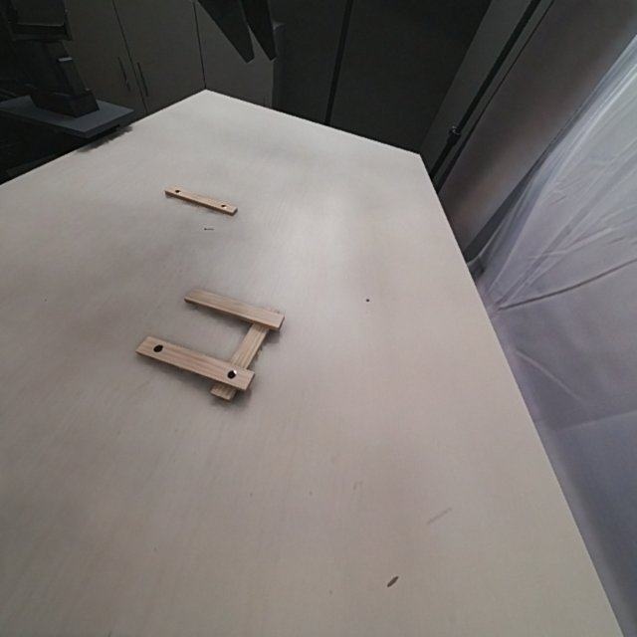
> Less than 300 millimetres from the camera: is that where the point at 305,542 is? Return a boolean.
true
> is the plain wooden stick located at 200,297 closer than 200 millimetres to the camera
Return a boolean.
false
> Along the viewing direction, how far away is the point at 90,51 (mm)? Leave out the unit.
1280
